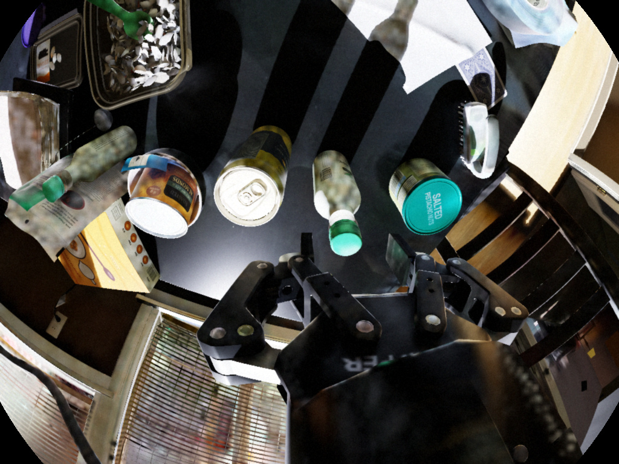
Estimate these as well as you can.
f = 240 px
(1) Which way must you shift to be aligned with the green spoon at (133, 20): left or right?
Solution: Left
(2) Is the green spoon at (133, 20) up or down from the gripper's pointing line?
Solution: Up
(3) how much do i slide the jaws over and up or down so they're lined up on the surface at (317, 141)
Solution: 1.7 centimetres left; 6.8 centimetres up
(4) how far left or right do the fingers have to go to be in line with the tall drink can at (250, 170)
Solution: 7.3 centimetres left
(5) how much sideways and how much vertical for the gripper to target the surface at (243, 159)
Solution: 7.9 centimetres left; 5.8 centimetres up
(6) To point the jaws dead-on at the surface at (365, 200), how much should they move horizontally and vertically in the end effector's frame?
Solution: 5.6 centimetres right; 1.8 centimetres down
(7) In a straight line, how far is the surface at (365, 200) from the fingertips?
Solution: 19.3 centimetres
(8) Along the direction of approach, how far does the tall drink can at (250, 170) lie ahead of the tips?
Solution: 2.1 centimetres
